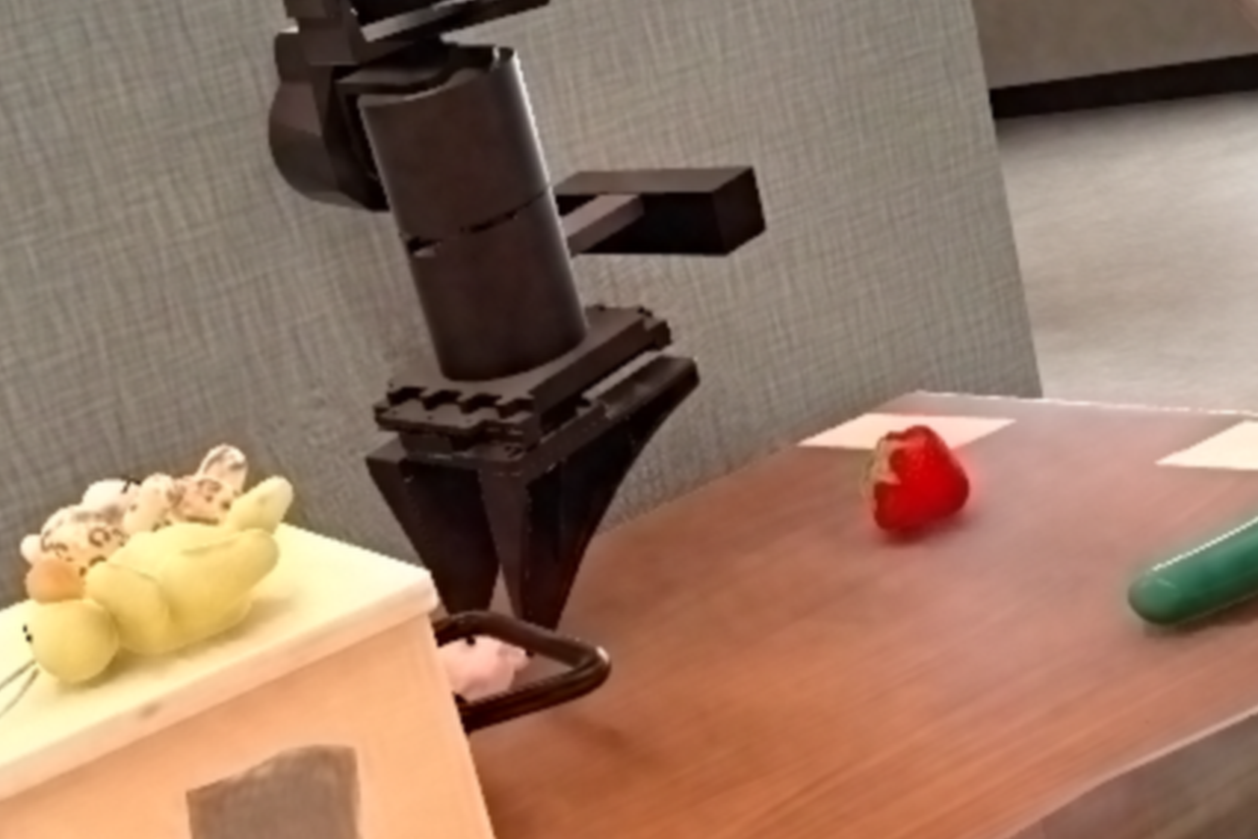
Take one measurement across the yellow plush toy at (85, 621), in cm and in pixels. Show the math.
Actual size ≈ 3.3 cm
Edge pixels: (59, 558), (105, 667)
Size in pixels = √((105 − 59)² + (667 − 558)²) = 118 px
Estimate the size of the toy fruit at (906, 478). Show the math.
Actual size ≈ 3.8 cm
Edge pixels: (865, 498), (956, 456)
Size in pixels = √((956 − 865)² + (498 − 456)²) = 100 px
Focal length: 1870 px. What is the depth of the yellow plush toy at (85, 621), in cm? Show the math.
Depth = focal length × actual size / size in pixels = 1870 × 3.3 / 118 = 52.3 cm
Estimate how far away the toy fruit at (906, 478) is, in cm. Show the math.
Depth = focal length × actual size / size in pixels = 1870 × 3.8 / 100 = 71.1 cm
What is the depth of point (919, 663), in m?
0.612
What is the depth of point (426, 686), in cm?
52.1
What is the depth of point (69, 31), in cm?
71.3
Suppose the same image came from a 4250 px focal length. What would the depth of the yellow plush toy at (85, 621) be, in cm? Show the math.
Depth = focal length × actual size / size in pixels = 4250 × 3.3 / 118 = 118.9 cm
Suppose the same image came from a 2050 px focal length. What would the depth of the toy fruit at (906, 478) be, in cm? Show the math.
Depth = focal length × actual size / size in pixels = 2050 × 3.8 / 100 = 77.9 cm
